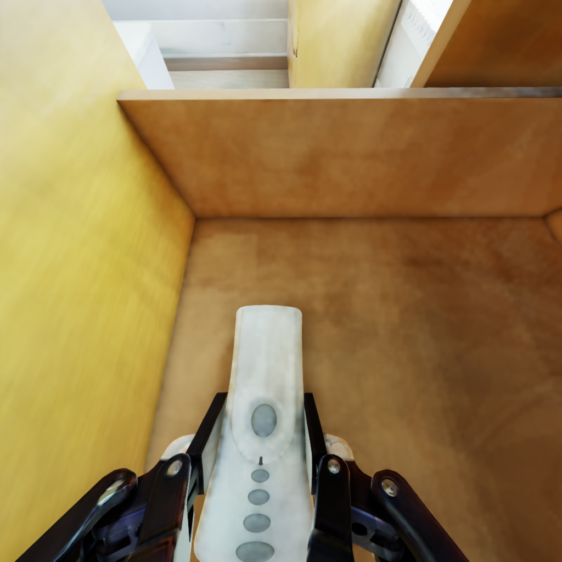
Input: Compute the depth of the surface at (75, 454) in camera coordinates.
Output: Looks like 3.3 inches.
Input: Could you check if the surface at (129, 490) is closer to the camera than 1 inch?
Output: no
Input: Camera-wise, the surface at (534, 443) or the surface at (4, 198), which is closer?
Output: The surface at (4, 198) is in front.
Input: Tell me how far into the scene the surface at (327, 476) sits, measured from the camera.
Output: Roughly 2.5 inches.
Input: Give the depth of the surface at (46, 228) relative to the camera.
Output: Close to 2.9 inches.
Input: Based on this photo, what's the distance between the surface at (75, 454) and the surface at (43, 305)?
Output: It comes to 3.0 inches.
Input: Work out how far the surface at (534, 443) is from the surface at (4, 198).
Output: They're about 13.3 inches apart.
